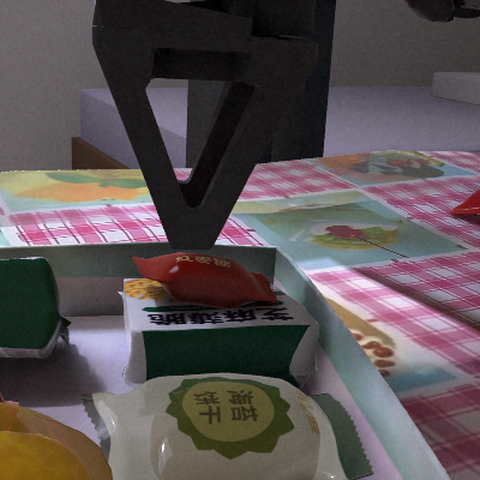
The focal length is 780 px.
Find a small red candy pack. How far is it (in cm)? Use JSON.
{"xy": [216, 289], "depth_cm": 27.8}
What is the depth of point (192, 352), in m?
0.266
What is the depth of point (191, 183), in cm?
29.8
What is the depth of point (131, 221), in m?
0.460
